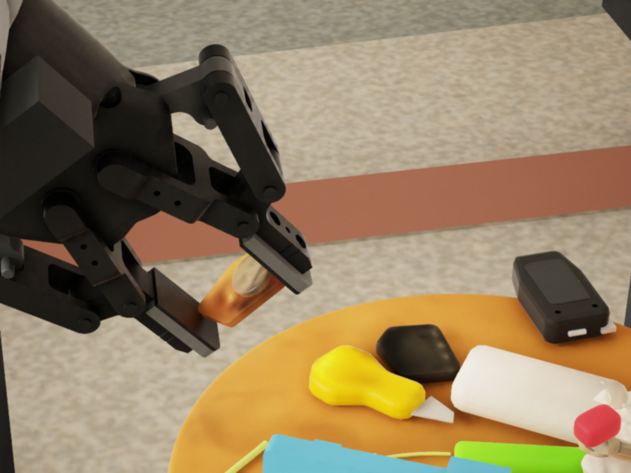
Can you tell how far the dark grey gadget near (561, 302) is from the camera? 101.1 cm
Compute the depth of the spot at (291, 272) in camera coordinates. 71.4 cm
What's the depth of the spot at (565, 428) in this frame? 93.0 cm
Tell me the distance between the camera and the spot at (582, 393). 94.1 cm
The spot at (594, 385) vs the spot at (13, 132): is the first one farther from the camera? yep
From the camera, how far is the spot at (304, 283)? 71.9 cm
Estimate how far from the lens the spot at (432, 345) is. 99.5 cm
